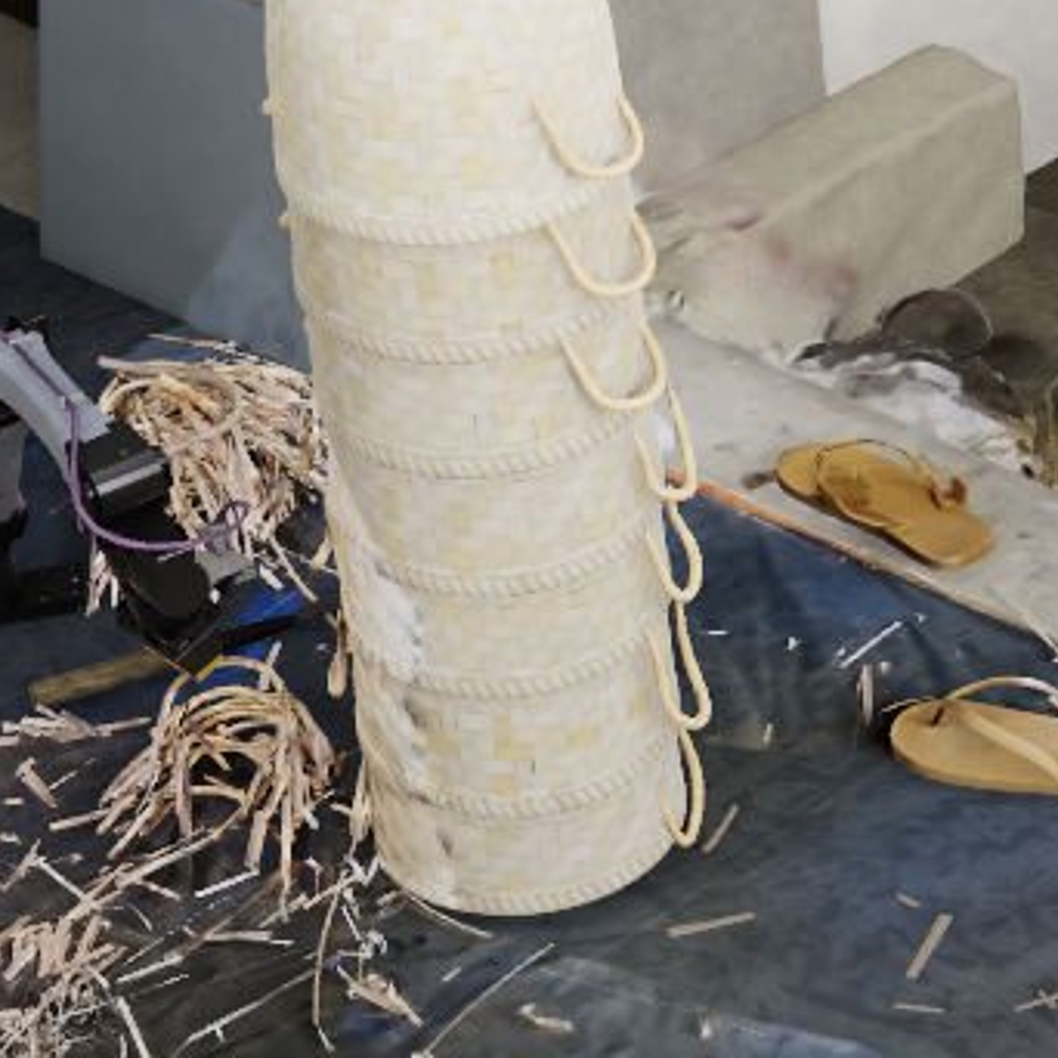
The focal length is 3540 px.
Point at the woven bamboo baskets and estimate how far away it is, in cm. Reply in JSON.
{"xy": [471, 406], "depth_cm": 288.9}
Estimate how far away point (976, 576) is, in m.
3.563
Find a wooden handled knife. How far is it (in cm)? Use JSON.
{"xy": [150, 666], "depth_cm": 360.5}
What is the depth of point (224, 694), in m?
3.491
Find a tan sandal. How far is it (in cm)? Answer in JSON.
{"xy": [929, 515], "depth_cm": 364.3}
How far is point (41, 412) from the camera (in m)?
3.326
